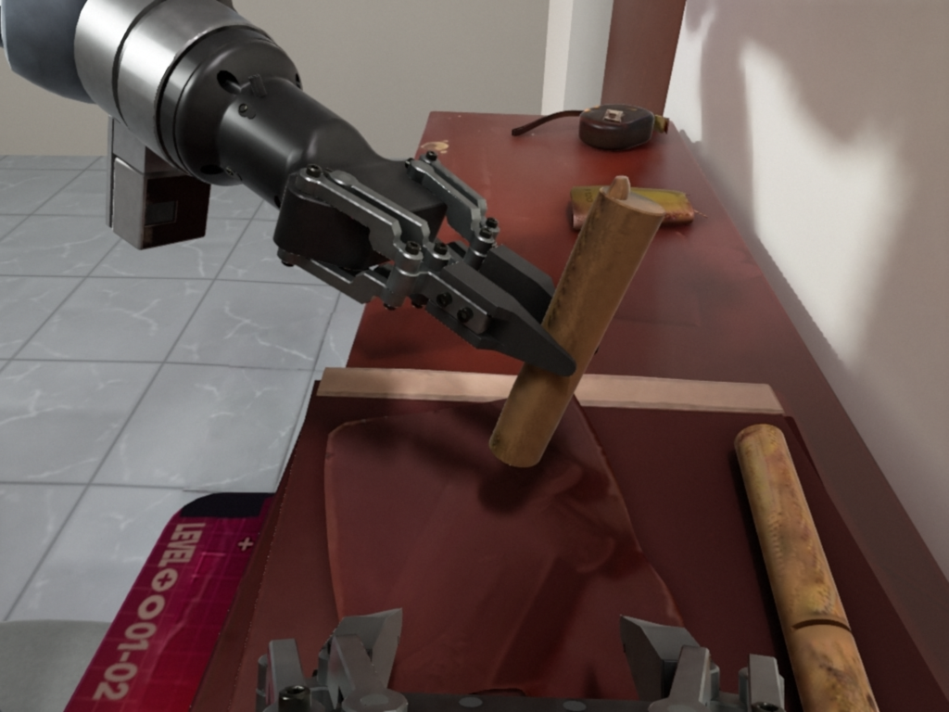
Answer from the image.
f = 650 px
Distance from the claw tips to the light wooden dowel located at (765,472) is estimated at 0.149 m.
The Euclidean distance from the gripper fingertips to the spot at pixel (831,504) is 0.185 m.
Lining the jaws up with the spot at pixel (593,658) requires a translation of 0.033 m to the right and 0.024 m down.
For the fingertips to be even with the spot at pixel (894,616), the arm must advance 0.054 m.
